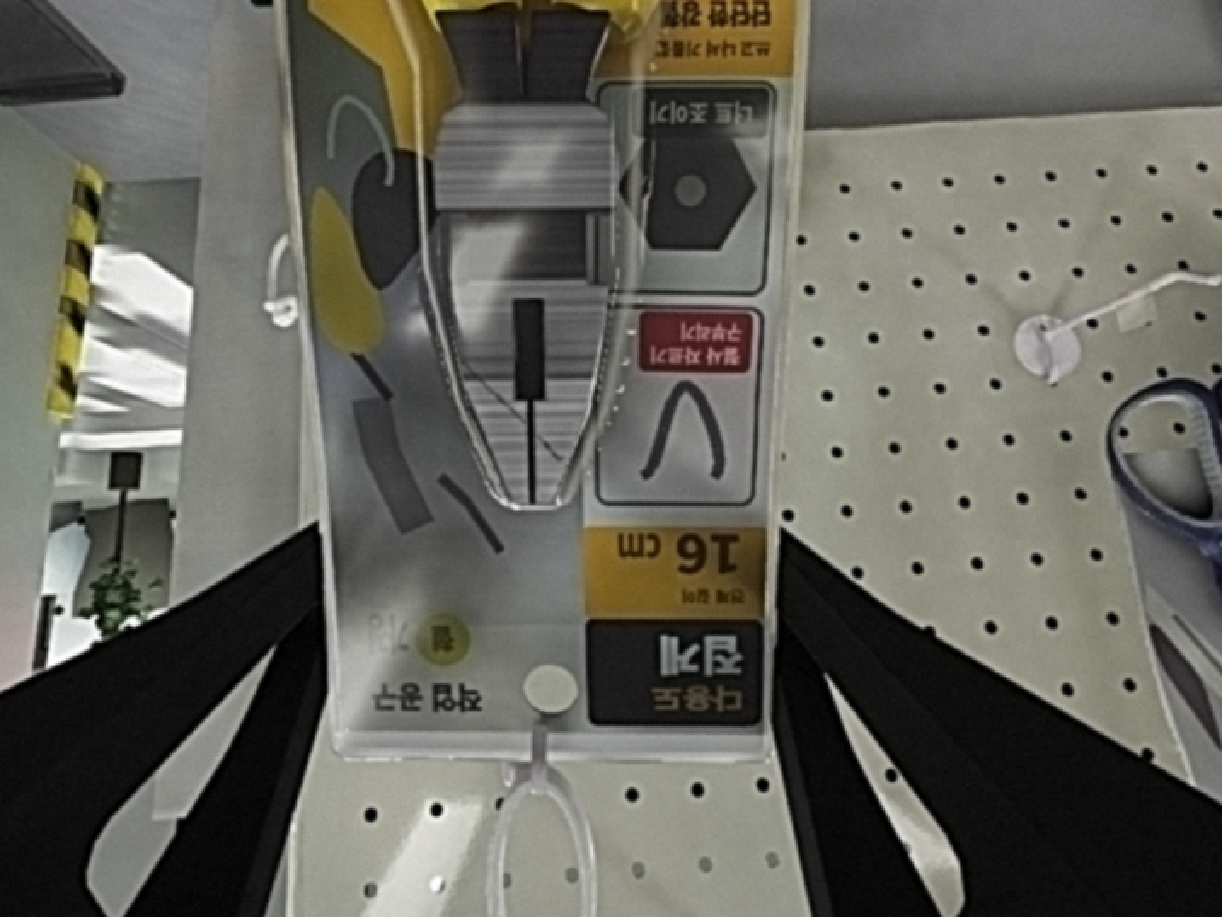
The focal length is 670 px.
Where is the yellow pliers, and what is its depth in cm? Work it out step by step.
Position in the image: (619, 360)
Endpoints: (305, 380), (786, 380)
Apparent size = 786 - 305 = 481 px
Physical size ≈ 7.1 cm
Depth = focal length × physical size / apparent size = 670 × 7.1 / 481 = 9.9 cm
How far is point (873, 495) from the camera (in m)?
0.33
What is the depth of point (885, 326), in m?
0.35
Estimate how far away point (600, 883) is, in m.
0.29
